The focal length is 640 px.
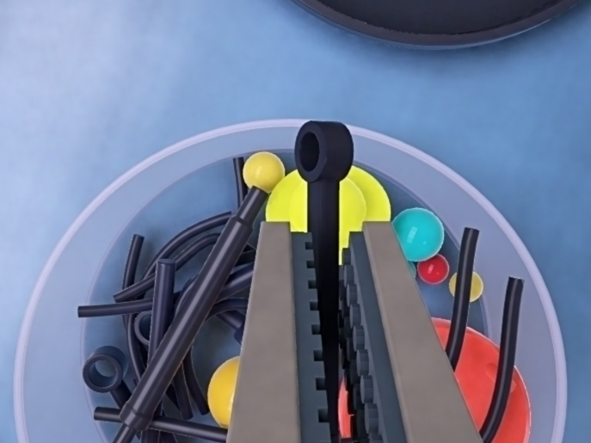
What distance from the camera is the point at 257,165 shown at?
0.550ft

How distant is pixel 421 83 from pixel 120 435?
0.12m

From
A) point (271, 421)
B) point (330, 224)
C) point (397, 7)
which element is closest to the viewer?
point (271, 421)

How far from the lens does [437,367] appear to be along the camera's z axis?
0.07 metres

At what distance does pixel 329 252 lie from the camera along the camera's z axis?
0.325 ft

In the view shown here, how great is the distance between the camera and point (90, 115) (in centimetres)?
17.8

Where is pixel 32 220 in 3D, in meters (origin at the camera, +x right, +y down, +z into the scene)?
(-0.075, 0.000, 0.180)

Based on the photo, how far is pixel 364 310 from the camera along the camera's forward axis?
8.0cm

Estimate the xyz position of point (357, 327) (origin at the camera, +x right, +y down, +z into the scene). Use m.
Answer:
(0.008, 0.013, 0.081)

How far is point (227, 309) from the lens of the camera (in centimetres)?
17.1

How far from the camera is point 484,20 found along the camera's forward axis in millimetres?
176

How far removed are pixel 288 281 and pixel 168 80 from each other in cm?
11.2

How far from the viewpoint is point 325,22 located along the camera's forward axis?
0.563ft

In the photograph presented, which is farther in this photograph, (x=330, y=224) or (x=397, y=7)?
(x=397, y=7)

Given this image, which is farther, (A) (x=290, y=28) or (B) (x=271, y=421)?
(A) (x=290, y=28)

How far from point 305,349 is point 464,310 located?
0.09 metres

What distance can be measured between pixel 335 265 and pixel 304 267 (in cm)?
1.4
